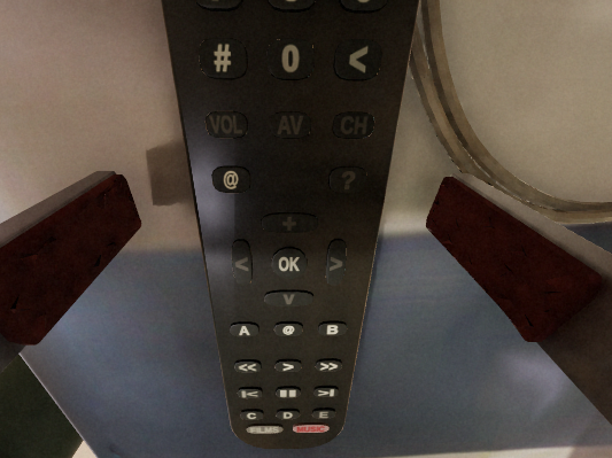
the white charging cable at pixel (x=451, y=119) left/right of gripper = Right
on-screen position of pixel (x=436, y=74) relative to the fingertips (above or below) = Above
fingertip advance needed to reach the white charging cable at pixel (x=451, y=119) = 1.4 cm
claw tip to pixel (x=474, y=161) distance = 6.4 cm
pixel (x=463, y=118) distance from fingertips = 5.8 cm
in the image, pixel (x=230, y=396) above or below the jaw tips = Below
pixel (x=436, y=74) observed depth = 6.8 cm
